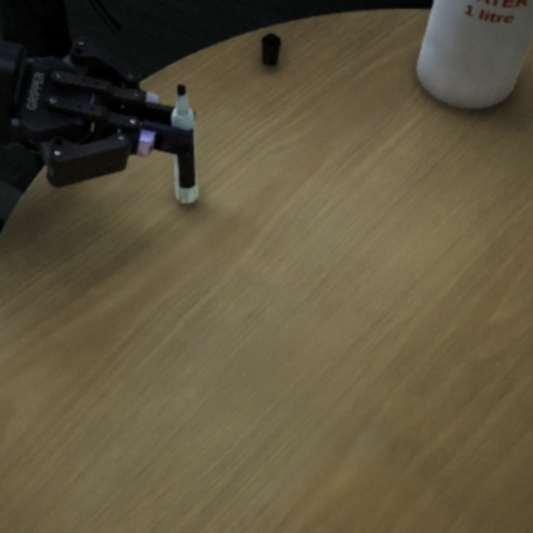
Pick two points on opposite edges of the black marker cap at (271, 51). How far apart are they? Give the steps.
True size ≈ 3.0 cm
Edges: (271, 32), (271, 64)
Size in pixels = 64 - 32 = 32 px
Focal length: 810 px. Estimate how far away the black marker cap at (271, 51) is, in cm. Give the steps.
Distance = focal length · true size / size in pixels = 810 · 3.0 / 32 = 75.9 cm
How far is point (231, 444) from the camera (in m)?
0.552
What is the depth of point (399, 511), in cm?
52.8
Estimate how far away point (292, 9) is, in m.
1.895
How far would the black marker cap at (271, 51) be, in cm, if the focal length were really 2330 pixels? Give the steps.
Distance = focal length · true size / size in pixels = 2330 · 3.0 / 32 = 218.4 cm
